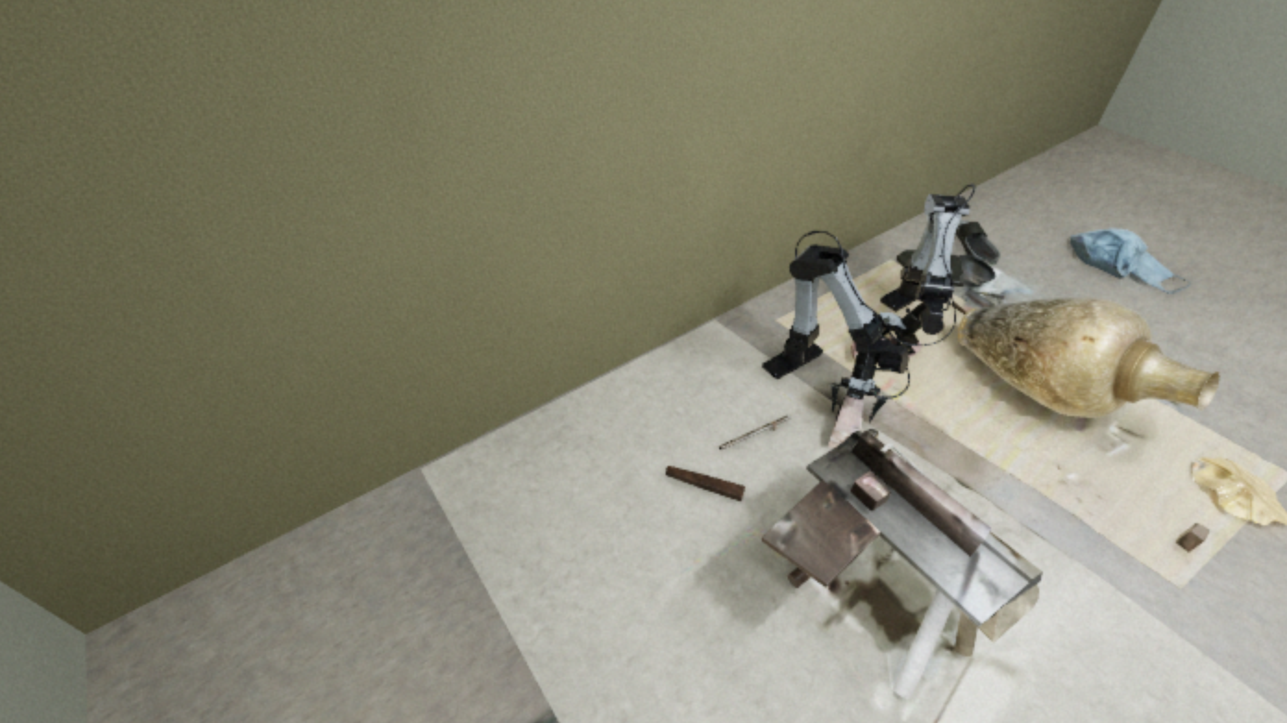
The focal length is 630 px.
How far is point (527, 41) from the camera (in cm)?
124.4
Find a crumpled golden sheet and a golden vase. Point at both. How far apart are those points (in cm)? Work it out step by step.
Crumpled golden sheet: at (1237, 496), depth ≈ 150.8 cm
Golden vase: at (1040, 357), depth ≈ 164.3 cm
Difference across the image ≈ 50.2 cm
Depth difference = 164.3 - 150.8 = 13.5 cm
Distance = √(difference across the image² + depth difference²) = √(50.2² + 13.5²) = 52.0 cm
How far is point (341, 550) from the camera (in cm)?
162.0
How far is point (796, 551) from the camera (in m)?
1.283
